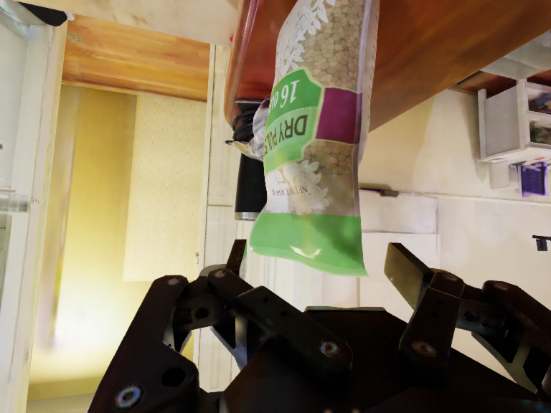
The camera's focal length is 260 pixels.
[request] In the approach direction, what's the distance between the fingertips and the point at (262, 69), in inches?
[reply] 7.5 in
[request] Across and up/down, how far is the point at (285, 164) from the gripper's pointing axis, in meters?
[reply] left 0.018 m, then up 0.052 m
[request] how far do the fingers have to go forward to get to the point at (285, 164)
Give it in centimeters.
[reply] 1.6 cm
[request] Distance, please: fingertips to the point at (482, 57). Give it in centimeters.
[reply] 28.6 cm
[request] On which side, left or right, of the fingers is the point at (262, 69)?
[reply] left
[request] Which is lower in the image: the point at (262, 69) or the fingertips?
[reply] the fingertips
